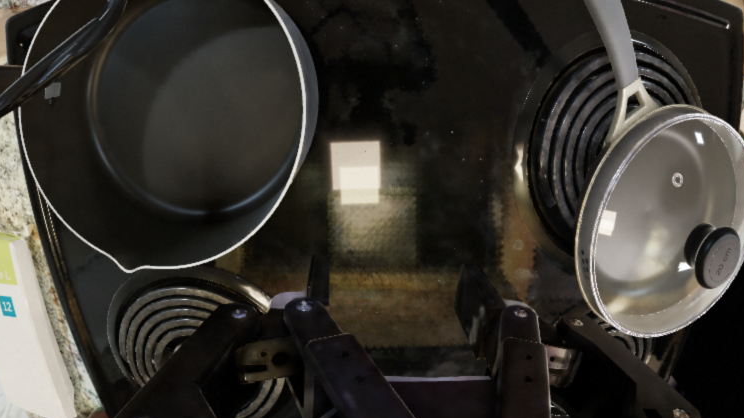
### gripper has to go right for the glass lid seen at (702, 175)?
yes

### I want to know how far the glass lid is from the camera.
22.3 cm

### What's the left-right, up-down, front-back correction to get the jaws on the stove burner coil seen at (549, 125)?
right: 14.9 cm, up: 5.4 cm, forward: 16.1 cm

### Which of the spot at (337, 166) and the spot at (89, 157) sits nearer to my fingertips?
the spot at (337, 166)

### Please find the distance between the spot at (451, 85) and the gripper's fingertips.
20.7 cm

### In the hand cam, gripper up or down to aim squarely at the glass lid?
up

